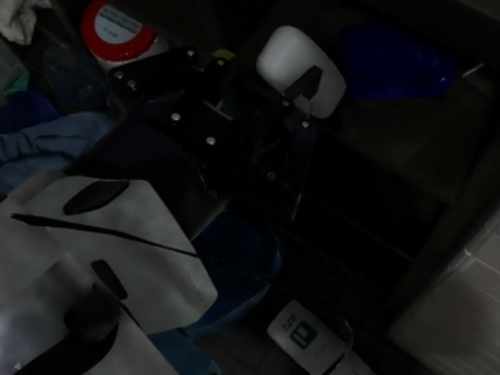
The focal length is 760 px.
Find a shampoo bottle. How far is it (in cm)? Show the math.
Pixel: (310, 331)
Edges: (289, 355), (322, 321)
Apparent size = sqrt((322 - 289)^2 + (355 - 321)^2) = 47 px
True size ≈ 7.3 cm
Distance = focal length * true size / apparent size = 760 * 7.3 / 47 = 118.0 cm
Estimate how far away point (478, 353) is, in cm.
88.0
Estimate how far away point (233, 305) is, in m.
1.11
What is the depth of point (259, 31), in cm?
71.5
